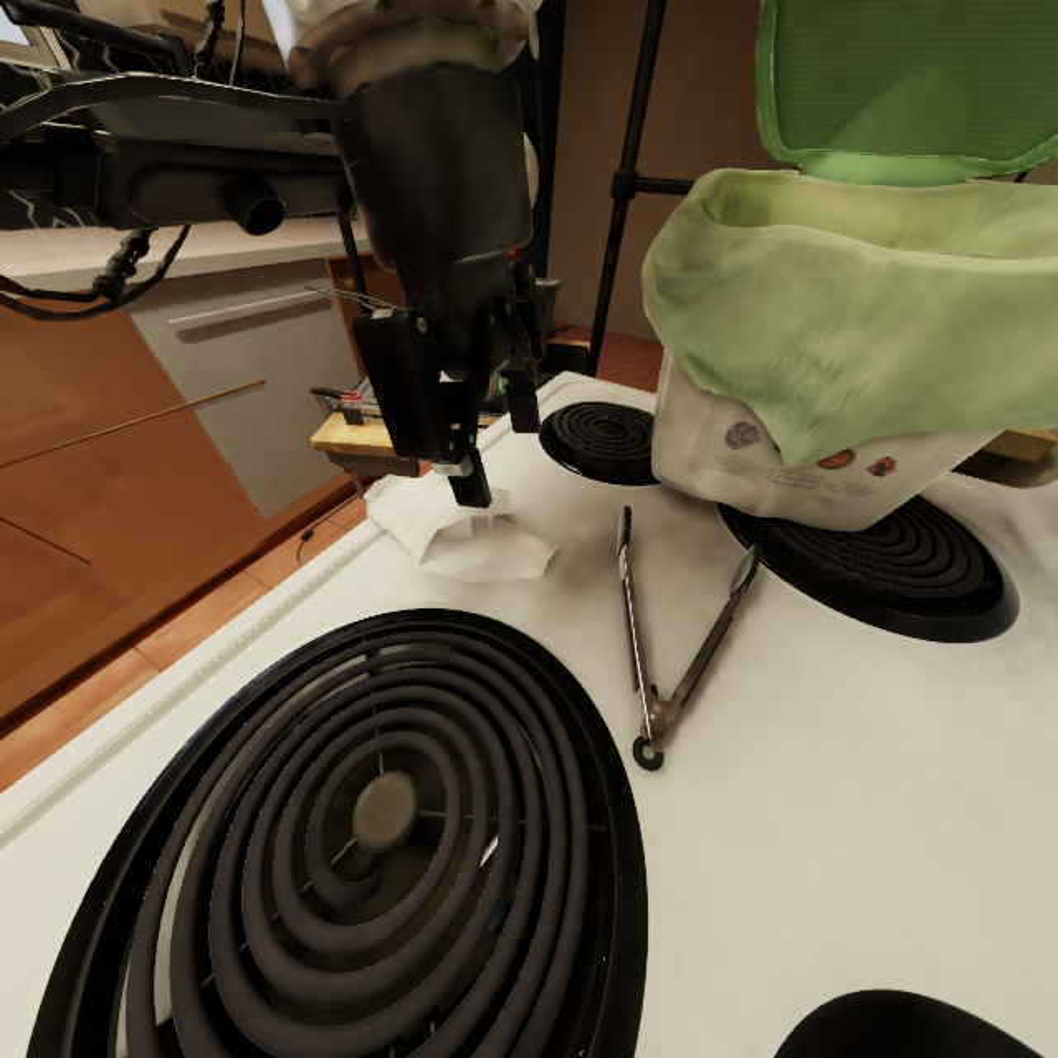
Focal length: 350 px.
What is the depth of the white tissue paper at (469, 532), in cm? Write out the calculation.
Physical size ≈ 16.3 cm
Opposite edges: (370, 519), (555, 544)
Size in pixels = √((555 - 370)² + (544 - 519)²) = 187 px
Depth = focal length · physical size / size in pixels = 350 · 16.3 / 187 = 30.5 cm
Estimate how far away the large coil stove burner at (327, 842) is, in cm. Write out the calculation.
Physical size ≈ 18.9 cm
Opposite edges: (167, 842), (588, 842)
Size in pixels = 588 - 167 = 421 px
Depth = focal length · physical size / size in pixels = 350 · 18.9 / 421 = 15.7 cm
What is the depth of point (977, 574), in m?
0.289
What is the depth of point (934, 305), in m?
0.181
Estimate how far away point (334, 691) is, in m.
0.220
